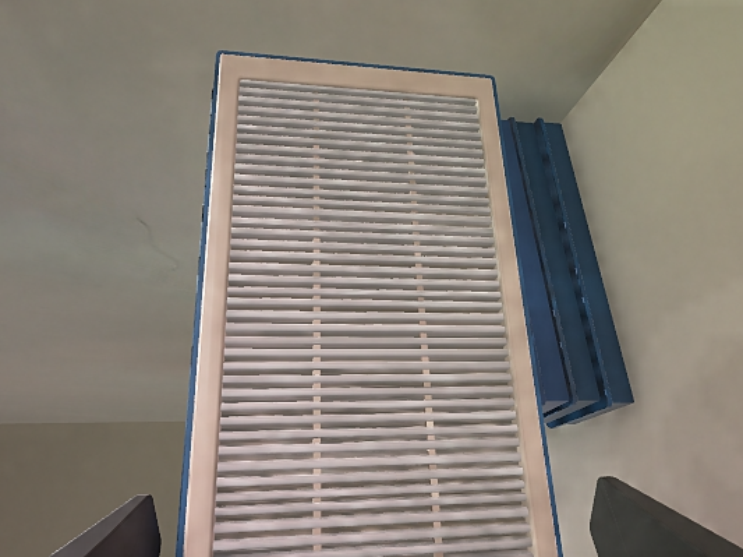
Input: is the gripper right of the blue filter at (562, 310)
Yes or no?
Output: No.
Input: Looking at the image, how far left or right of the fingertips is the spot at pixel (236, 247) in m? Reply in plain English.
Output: Probably 0.032 metres to the left.
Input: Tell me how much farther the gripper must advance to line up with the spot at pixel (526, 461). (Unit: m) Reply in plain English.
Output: I'd say 0.013 metres.
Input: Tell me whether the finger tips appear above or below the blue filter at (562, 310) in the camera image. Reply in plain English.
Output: The finger tips appear below the blue filter at (562, 310) in the camera image.
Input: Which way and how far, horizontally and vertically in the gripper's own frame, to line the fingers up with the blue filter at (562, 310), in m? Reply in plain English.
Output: Move 0.120 metres to the right and 0.046 metres down.
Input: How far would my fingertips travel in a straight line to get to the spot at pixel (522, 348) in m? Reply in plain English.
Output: About 0.052 metres straight-line.
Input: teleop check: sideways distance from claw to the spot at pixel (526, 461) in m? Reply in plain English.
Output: 0.035 metres to the right, roughly.
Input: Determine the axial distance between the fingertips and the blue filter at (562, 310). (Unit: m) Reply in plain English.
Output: Something like 0.198 metres.
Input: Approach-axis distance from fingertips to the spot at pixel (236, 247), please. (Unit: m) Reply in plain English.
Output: Estimated 0.040 metres.
